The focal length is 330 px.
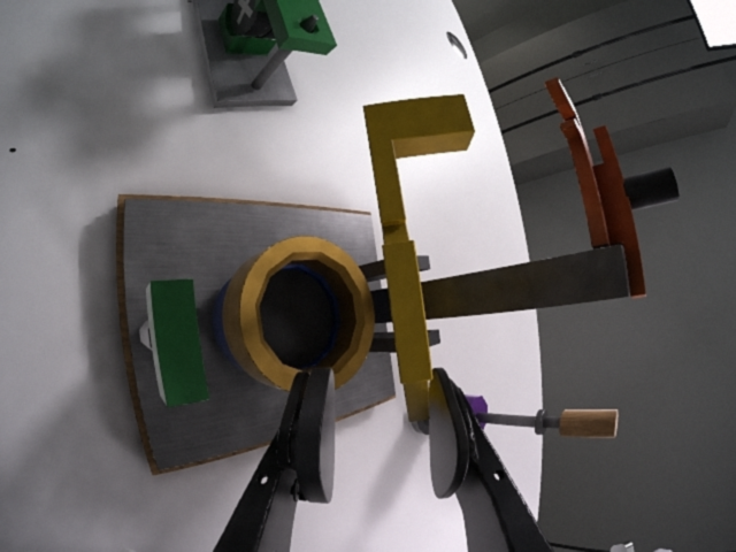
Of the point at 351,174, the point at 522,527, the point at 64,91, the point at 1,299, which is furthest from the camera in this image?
the point at 351,174

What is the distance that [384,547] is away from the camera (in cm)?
23.5

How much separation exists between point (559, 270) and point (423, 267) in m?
0.07

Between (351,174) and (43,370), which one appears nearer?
(43,370)

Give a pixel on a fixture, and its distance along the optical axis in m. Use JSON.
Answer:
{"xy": [162, 297], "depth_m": 0.078}

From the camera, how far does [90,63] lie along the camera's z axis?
132mm

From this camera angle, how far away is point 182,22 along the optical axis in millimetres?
179

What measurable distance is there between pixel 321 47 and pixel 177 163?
0.12 m

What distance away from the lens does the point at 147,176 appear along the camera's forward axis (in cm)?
16.3

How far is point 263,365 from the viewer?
12.3 cm

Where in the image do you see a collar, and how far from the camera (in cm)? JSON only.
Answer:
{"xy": [262, 362], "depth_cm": 12.2}

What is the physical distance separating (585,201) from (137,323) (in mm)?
220

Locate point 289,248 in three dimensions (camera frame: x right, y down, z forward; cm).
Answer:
(-3.4, -1.2, 13.9)

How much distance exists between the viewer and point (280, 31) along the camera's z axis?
0.15m

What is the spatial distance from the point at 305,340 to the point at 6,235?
0.597 ft

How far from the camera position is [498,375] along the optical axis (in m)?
0.41

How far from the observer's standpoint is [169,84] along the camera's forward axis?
0.17 meters

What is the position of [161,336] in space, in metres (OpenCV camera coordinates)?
(-0.056, 0.016, 0.076)

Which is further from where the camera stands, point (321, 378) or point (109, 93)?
point (109, 93)
